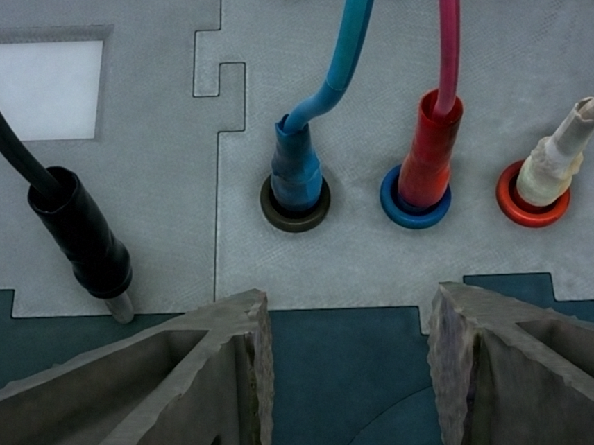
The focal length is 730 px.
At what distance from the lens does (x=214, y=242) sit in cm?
13.9

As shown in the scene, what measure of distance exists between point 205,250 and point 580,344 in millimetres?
85

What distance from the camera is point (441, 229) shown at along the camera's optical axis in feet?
0.456

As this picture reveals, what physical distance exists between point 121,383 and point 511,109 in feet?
0.361

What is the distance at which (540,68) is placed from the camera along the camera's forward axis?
15.1cm

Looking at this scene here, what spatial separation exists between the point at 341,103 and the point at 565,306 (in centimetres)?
5.9

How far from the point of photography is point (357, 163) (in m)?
0.144

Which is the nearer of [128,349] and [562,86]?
[128,349]

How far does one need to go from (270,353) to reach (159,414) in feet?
0.138

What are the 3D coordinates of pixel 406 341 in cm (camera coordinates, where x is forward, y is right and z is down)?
(13.1, 2.0, 2.1)

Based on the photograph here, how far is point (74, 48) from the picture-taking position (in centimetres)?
15.8

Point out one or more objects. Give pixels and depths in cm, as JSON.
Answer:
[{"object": "red wire plug", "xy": [431, 172], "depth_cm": 12.5}, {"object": "pinkish-red wire", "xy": [450, 81], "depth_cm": 9.3}, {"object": "black wire plug", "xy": [95, 253], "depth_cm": 10.6}, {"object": "white wire plug", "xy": [556, 156], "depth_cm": 12.0}, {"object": "blue wire plug", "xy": [286, 186], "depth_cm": 12.8}]

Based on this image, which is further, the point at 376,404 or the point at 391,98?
the point at 391,98

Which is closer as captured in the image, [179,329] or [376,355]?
[179,329]

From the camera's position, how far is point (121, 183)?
145 mm

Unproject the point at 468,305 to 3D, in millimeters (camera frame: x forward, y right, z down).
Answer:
(76, 18, 9)

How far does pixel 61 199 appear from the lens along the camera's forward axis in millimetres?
97

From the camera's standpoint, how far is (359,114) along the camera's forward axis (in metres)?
0.149
